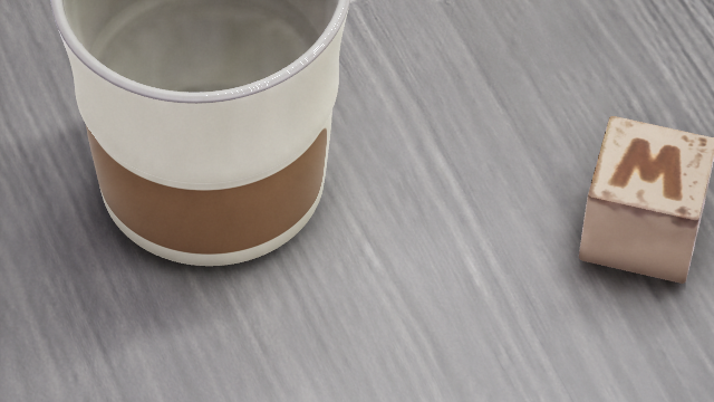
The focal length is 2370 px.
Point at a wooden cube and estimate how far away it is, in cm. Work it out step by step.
Location: (643, 163)
Edge pixels: (629, 271), (662, 127)
Size in pixels = sqrt((662 - 629)^2 + (271 - 127)^2) = 148 px
True size: about 4.1 cm
Distance from the camera = focal length * true size / size in pixels = 2370 * 4.1 / 148 = 65.7 cm
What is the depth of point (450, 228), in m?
0.671
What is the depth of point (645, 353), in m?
0.646
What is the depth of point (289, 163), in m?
0.633
